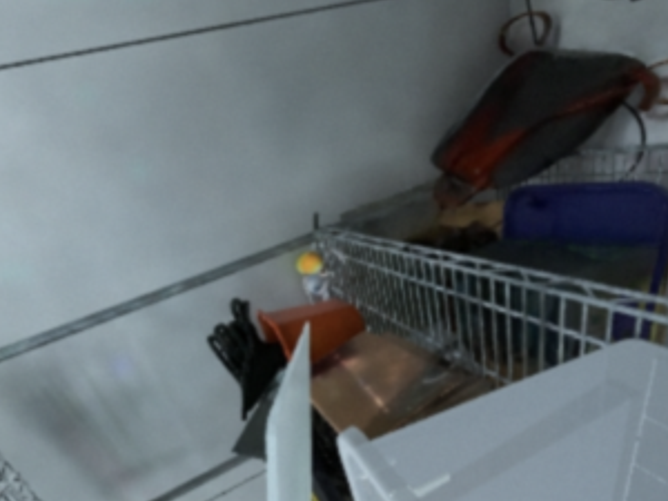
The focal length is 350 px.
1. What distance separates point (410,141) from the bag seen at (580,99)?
36.3 centimetres
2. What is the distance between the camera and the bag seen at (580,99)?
87.7 centimetres
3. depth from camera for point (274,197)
88.2 centimetres
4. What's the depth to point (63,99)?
66.8 centimetres
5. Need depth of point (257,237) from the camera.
87.6 centimetres
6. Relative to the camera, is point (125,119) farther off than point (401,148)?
no
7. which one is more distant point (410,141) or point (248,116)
point (410,141)
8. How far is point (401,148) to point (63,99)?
76.4 centimetres
